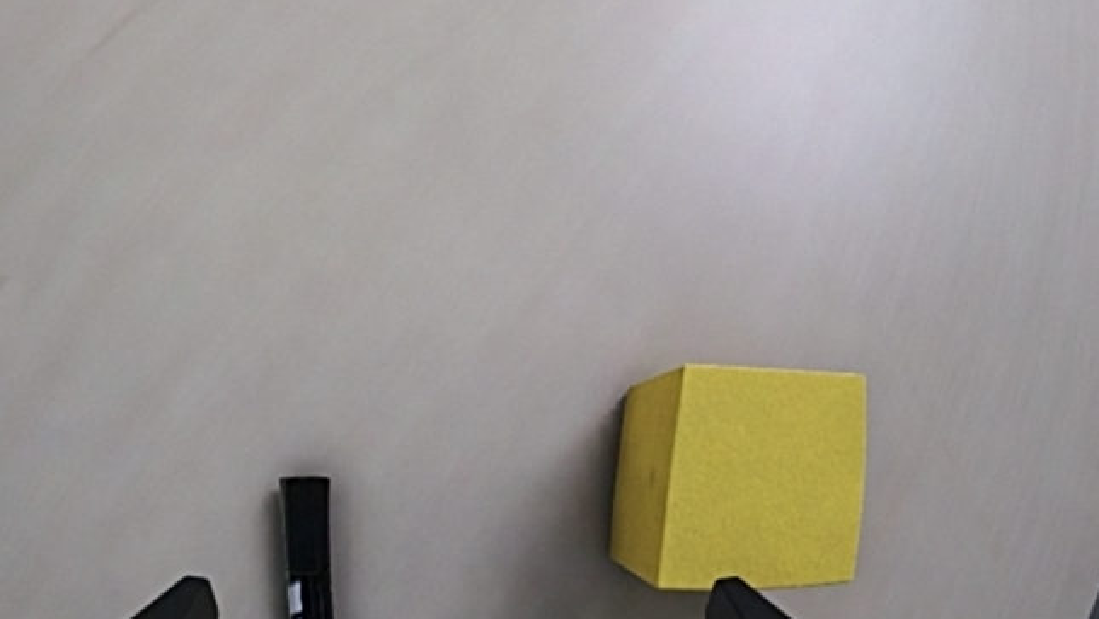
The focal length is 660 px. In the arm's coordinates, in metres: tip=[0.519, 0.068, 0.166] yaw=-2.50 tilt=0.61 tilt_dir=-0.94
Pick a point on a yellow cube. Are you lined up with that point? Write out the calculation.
Yellow cube: pixel (735, 478)
Going straight down, the gripper lands at: (460, 536)
Gap right in the picture: about 0.072 m
Gap up in the picture: about 0.018 m
Picture right, in the arm's axes = (cos(yaw), sin(yaw)) = (cos(-2.50), sin(-2.50)) = (-0.801, -0.598)
Picture up, in the arm's axes = (-sin(yaw), cos(yaw)) = (0.598, -0.801)
Move = gap right * picture right + gap up * picture up = 0.072 * (-0.801, -0.598) + 0.018 * (0.598, -0.801) = (-0.047, -0.057) m
Target = tip + move = (0.519, 0.068) + (-0.047, -0.057) = (0.472, 0.011) m
Length of the move = sqrt((-0.047)^2 + (-0.057)^2) = 0.074 m
Lined up (within 0.02 m)? 0.074 >= 0.02, so no
